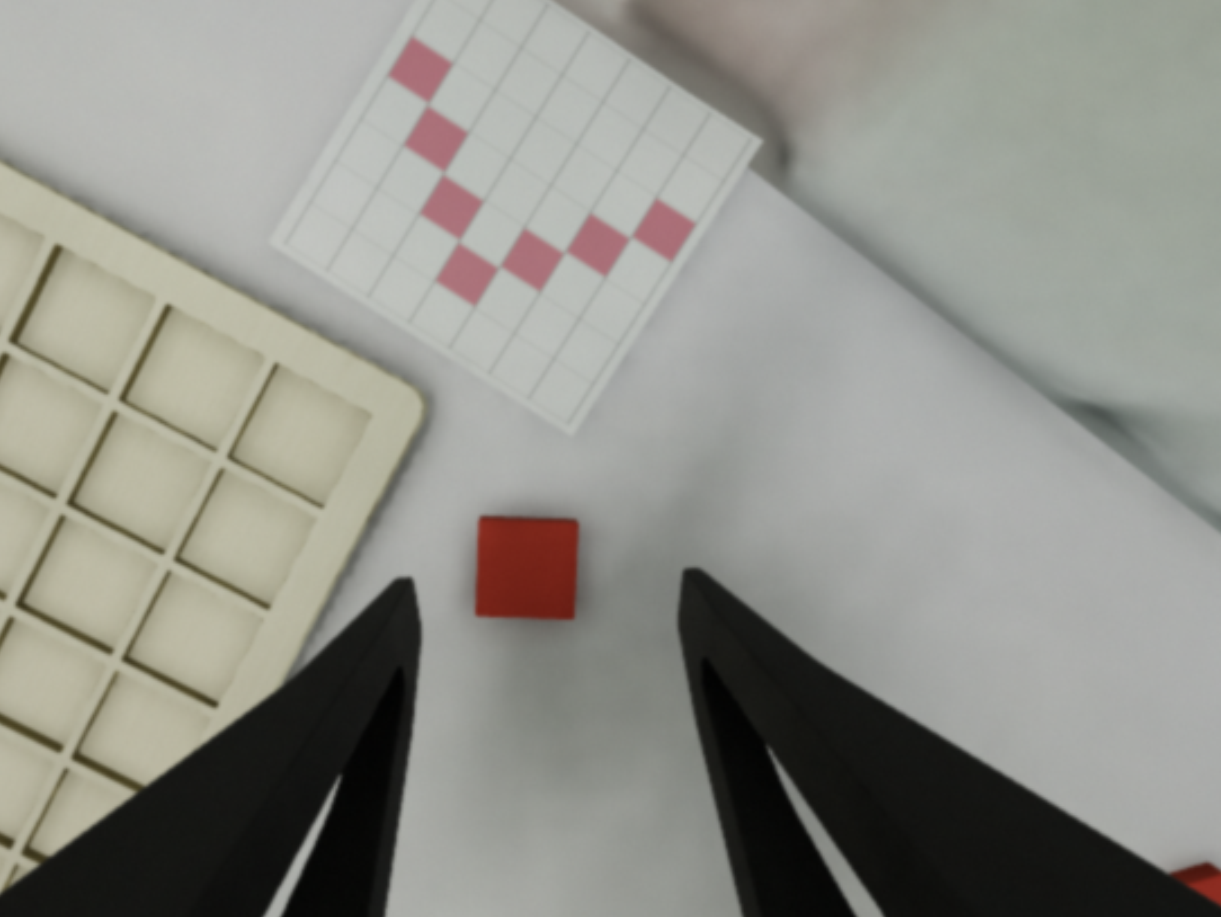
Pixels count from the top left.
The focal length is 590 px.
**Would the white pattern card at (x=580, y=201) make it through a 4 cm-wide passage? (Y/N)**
N

